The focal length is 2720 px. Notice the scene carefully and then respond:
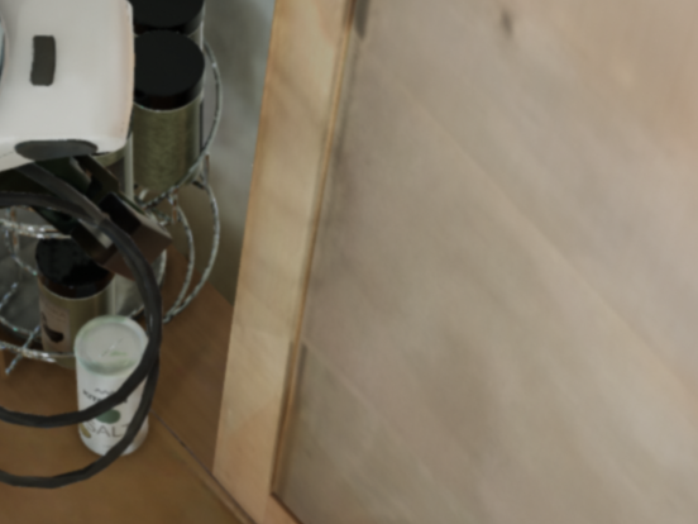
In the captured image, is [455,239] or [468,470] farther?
[468,470]

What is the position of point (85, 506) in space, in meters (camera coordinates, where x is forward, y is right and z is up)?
(1.538, -0.149, -0.138)

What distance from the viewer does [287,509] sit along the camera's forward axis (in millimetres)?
1499

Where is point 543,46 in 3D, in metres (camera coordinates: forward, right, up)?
(1.088, 0.078, 0.086)

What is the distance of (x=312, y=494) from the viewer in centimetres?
146.6

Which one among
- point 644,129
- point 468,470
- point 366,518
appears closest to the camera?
point 644,129

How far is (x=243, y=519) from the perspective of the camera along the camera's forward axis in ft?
5.051

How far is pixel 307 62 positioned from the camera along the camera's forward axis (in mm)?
1236

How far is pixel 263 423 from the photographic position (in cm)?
146.3

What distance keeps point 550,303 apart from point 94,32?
0.233 metres

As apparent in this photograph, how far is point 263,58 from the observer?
58.35 inches

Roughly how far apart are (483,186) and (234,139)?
1.382 feet

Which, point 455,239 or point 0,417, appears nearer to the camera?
point 0,417

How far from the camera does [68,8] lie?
3.619 feet

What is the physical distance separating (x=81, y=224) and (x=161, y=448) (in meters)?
0.386

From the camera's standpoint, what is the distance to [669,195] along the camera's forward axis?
1069mm

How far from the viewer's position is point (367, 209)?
4.154ft

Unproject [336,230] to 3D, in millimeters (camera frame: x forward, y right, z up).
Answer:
(1300, -6, 15)

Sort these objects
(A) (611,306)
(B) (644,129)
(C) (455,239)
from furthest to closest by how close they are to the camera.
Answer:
1. (C) (455,239)
2. (A) (611,306)
3. (B) (644,129)

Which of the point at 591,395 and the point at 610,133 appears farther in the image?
the point at 591,395

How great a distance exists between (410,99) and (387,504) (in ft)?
0.948

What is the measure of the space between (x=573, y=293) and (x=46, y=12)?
0.253m

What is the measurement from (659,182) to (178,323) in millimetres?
587
